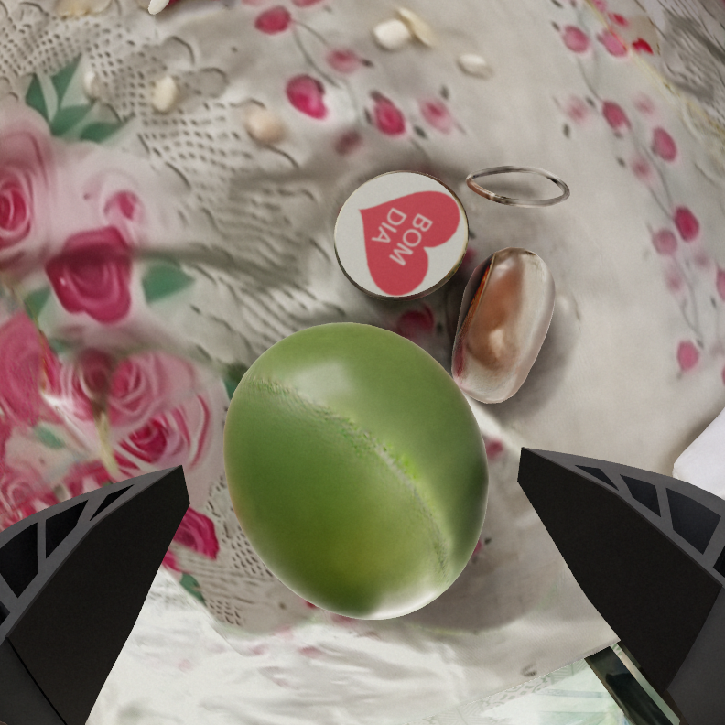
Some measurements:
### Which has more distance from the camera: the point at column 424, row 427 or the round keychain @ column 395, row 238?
round keychain @ column 395, row 238

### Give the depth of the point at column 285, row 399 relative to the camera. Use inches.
4.0

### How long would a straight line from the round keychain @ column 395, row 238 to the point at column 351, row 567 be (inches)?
3.4

